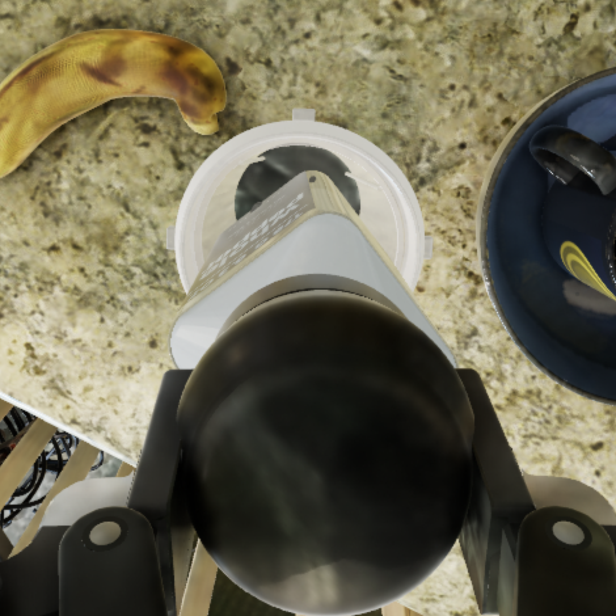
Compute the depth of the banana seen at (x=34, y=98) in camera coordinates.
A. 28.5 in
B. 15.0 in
B
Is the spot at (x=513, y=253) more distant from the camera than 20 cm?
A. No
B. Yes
B
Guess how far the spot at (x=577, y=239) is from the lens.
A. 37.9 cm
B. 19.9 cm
A
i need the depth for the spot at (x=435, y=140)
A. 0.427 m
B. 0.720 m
A
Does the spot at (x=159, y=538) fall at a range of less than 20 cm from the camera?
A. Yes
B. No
A
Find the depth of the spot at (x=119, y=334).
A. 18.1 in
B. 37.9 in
A
